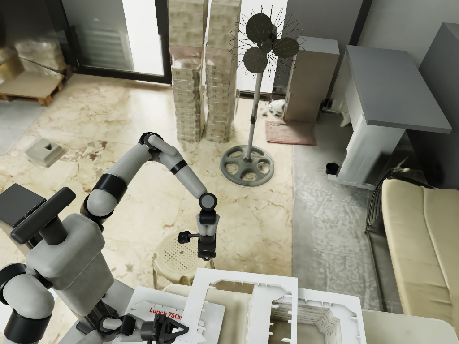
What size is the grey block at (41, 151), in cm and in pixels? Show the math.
True size: about 23.6 cm
Opposite edges: (31, 161), (53, 142)
Size in the image = sqrt((53 - 31)^2 + (161 - 142)^2) = 29 px
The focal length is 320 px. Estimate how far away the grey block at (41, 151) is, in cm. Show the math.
Depth = focal length * true size / size in the image = 320 * 23.6 / 29 = 260.4 cm
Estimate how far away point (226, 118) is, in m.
2.75
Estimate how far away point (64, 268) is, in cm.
88.8
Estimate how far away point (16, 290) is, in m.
0.80
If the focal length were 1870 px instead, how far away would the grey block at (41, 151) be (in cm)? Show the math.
Depth = focal length * true size / size in the image = 1870 * 23.6 / 29 = 1521.8 cm
